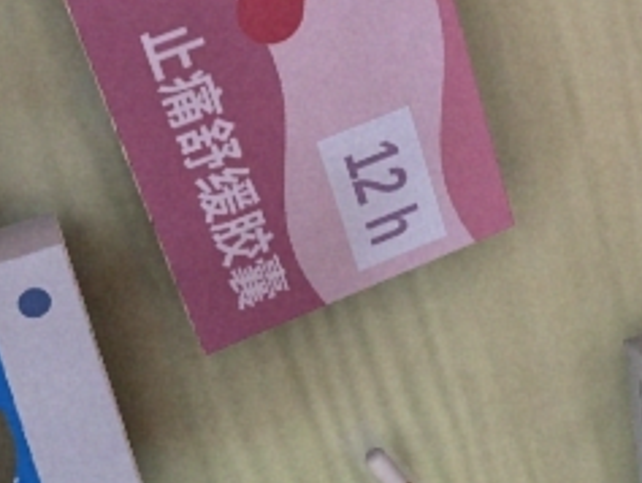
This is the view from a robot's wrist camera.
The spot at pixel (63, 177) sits 259 mm from the camera.
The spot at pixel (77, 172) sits 259 mm from the camera.
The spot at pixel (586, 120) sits 286 mm from the camera.
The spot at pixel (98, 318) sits 271 mm from the camera.
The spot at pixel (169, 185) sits 244 mm from the camera.
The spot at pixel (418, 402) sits 300 mm from the camera.
